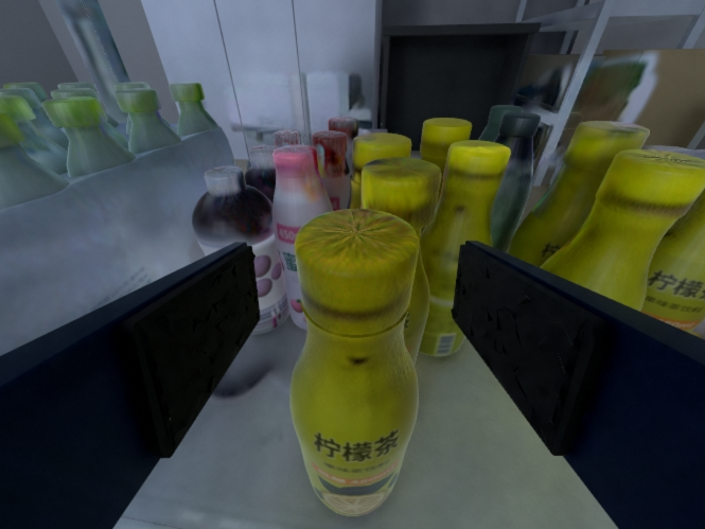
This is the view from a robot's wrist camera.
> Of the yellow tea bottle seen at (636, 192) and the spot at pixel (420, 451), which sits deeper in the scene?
the spot at pixel (420, 451)
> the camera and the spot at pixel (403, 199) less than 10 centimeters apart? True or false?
false
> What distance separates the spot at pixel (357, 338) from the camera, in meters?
0.096 meters
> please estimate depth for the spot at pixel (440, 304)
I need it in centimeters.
25.6 centimeters
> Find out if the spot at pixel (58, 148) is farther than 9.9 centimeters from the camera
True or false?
true
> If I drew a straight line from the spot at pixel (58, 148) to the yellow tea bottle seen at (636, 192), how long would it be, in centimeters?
40.7 centimeters
